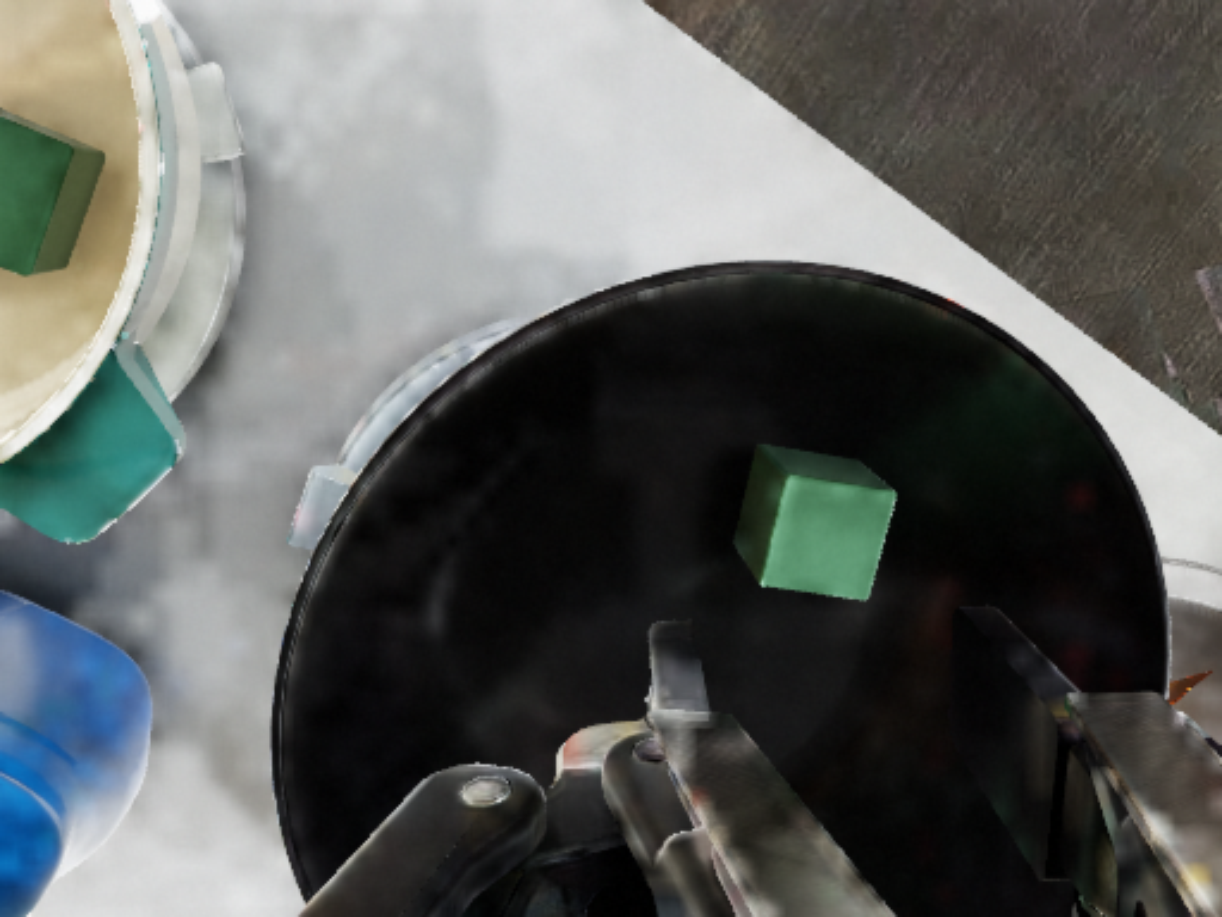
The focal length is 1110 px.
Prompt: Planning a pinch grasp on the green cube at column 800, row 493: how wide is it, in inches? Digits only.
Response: 1.3

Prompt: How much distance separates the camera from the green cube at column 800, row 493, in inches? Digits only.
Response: 9.1

